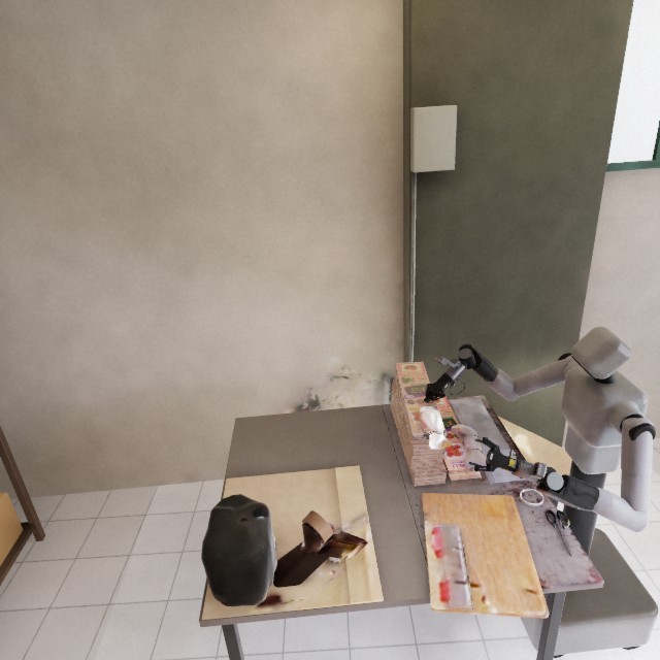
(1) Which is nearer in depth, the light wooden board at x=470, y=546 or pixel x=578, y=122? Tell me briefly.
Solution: Closer: the light wooden board at x=470, y=546
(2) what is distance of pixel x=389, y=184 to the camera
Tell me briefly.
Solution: Approximately 2.63 meters.
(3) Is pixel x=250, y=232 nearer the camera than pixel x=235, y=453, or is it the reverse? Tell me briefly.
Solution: Pretty sure it's pixel x=235, y=453.
